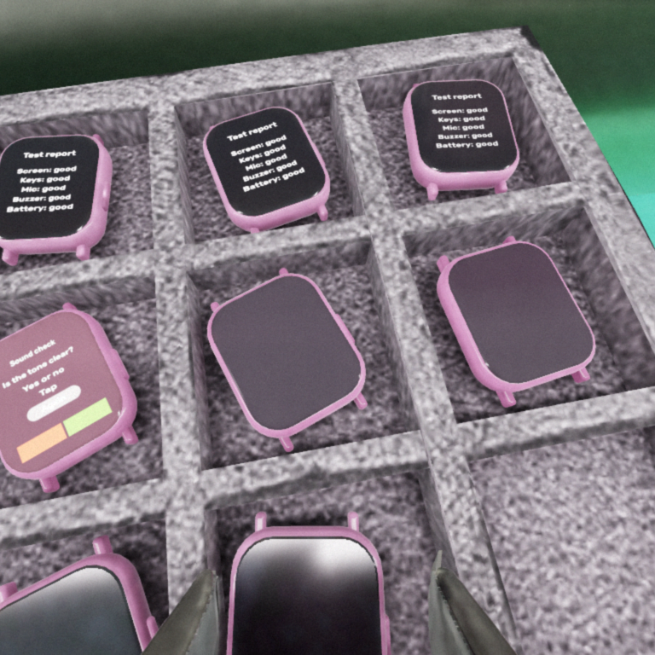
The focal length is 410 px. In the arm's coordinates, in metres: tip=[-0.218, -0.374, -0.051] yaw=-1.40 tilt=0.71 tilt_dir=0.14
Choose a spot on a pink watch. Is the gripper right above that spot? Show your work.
Pink watch: at (301, 355)
Where the gripper would land: (323, 579)
Offset right in the image ≈ -0.007 m
Offset up in the image ≈ 0.056 m
Image right, in the arm's axes = (cos(yaw), sin(yaw)) = (cos(-1.40), sin(-1.40)) = (0.170, -0.985)
Image up, in the arm's axes = (-sin(yaw), cos(yaw)) = (0.985, 0.170)
Move = offset right × image right + offset up × image up = -0.007 × (0.170, -0.985) + 0.056 × (0.985, 0.170) = (0.054, 0.016) m
New position = tip + move = (-0.218, -0.374) + (0.054, 0.016) = (-0.164, -0.358) m
Distance to move = √(0.054² + 0.016²) = 0.056 m
Lined up (within 0.02 m)? 0.056 ≥ 0.02, so no
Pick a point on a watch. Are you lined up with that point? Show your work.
Watch: at (265, 170)
Where the gripper would land: (323, 579)
Offset right in the image ≈ -0.021 m
Offset up in the image ≈ 0.121 m
Image right, in the arm's axes = (cos(yaw), sin(yaw)) = (cos(-1.40), sin(-1.40)) = (0.170, -0.985)
Image up, in the arm's axes = (-sin(yaw), cos(yaw)) = (0.985, 0.170)
Move = offset right × image right + offset up × image up = -0.021 × (0.170, -0.985) + 0.121 × (0.985, 0.170) = (0.116, 0.041) m
New position = tip + move = (-0.218, -0.374) + (0.116, 0.041) = (-0.102, -0.333) m
Distance to move = √(0.116² + 0.041²) = 0.123 m
Lined up (within 0.02 m)? 0.123 ≥ 0.02, so no
